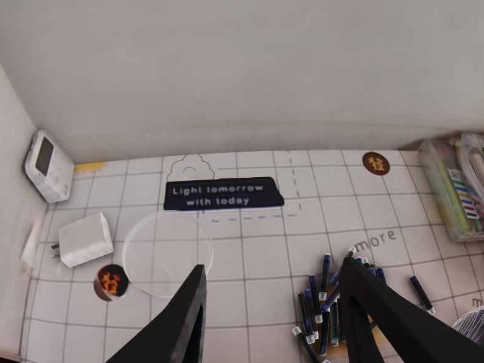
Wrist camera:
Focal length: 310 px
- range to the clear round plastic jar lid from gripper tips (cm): 23
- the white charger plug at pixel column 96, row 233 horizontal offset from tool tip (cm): left: 17
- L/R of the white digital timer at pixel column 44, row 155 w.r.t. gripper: left
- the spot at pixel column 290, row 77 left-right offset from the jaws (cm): right: 4
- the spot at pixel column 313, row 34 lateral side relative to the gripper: right
